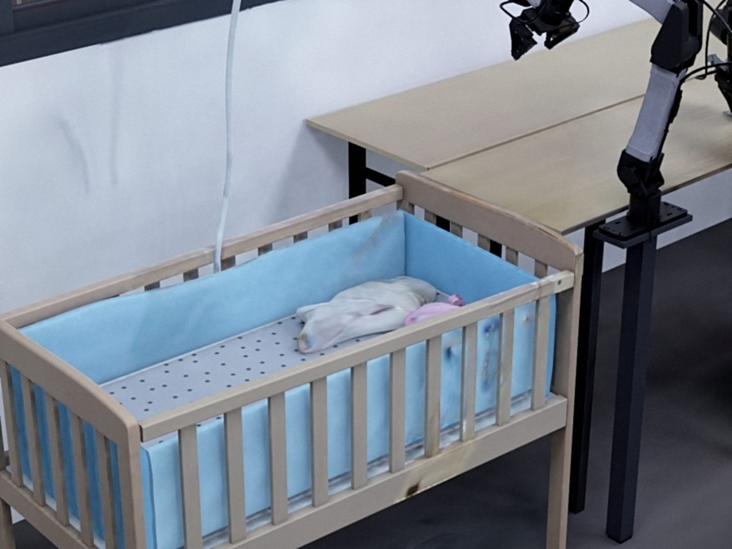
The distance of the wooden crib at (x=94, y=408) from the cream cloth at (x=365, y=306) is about 3 feet.
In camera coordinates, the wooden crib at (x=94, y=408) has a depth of 9 feet.
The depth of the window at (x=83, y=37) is 11 feet.
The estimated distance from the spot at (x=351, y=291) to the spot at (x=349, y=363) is 2 feet.
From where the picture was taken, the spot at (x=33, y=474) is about 10 feet away.
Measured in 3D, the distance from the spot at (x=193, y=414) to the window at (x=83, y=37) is 3 feet.
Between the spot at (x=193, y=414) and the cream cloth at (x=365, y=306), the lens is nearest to the spot at (x=193, y=414).
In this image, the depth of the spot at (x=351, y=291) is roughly 11 feet.
